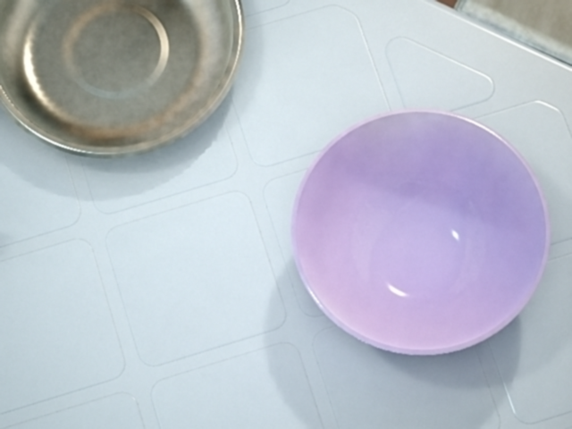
How far away does the purple bowl at (x=420, y=231) sit from the point where this was shot? Answer in a sentence.
The distance between the lens and the purple bowl at (x=420, y=231) is 1.20 m.

In this image, is the surface at (x=455, y=347) over 0.51 m away from the camera? (yes/no)
Yes.

What's the depth to the surface at (x=49, y=182)? Answer in a sentence.
The scene depth at the surface at (x=49, y=182) is 1.22 m.

How far does the surface at (x=61, y=155) lie from the point of view of this shot? Answer in a sentence.
The scene depth at the surface at (x=61, y=155) is 1.23 m.

Where along the depth axis is the surface at (x=138, y=25), counting from the camera? Answer in a sentence.
By my estimate, the surface at (x=138, y=25) is 1.25 m from the camera.

Find the distance between the surface at (x=248, y=307) and the camera. Answer in a sentence.
From the viewpoint of this photo, the surface at (x=248, y=307) is 1.19 m away.

